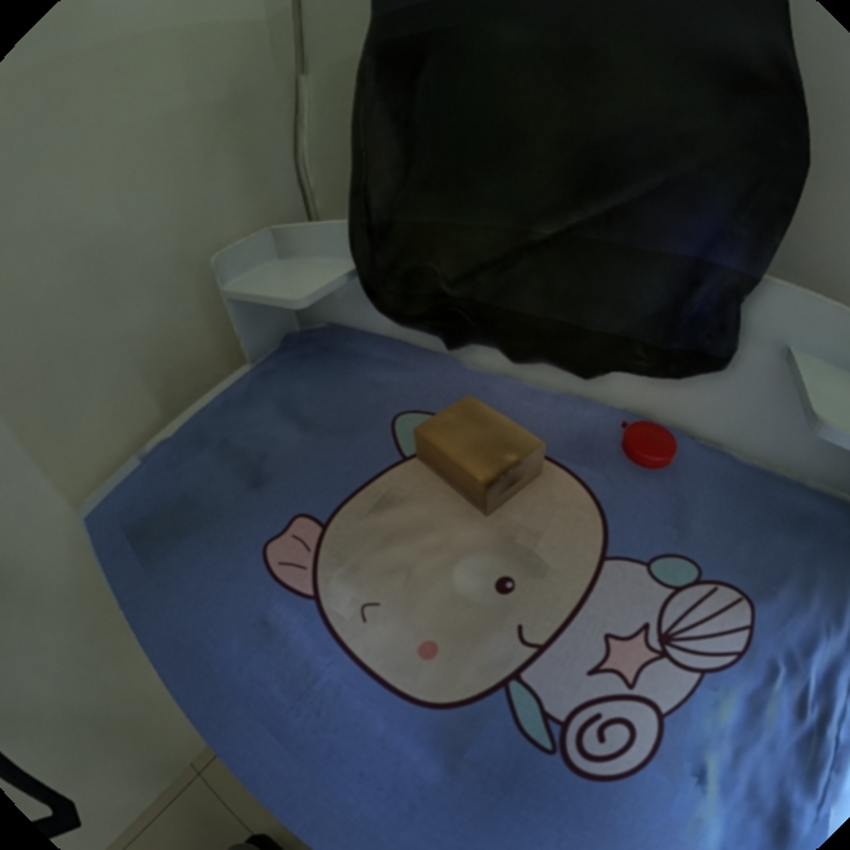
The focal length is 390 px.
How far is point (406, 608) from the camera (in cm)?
23.9
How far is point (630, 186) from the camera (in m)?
0.215
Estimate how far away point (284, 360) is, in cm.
49.8
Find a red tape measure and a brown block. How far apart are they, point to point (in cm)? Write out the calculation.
Red tape measure: pixel (639, 450), depth ≈ 29.6 cm
Brown block: pixel (447, 443), depth ≈ 30.2 cm
Difference in the image plane ≈ 16.0 cm
Depth difference = 30.2 − 29.6 = 0.6 cm
Total distance = √(difference in the image plane² + depth difference²) = √(16.0² + 0.6²) = 16.0 cm
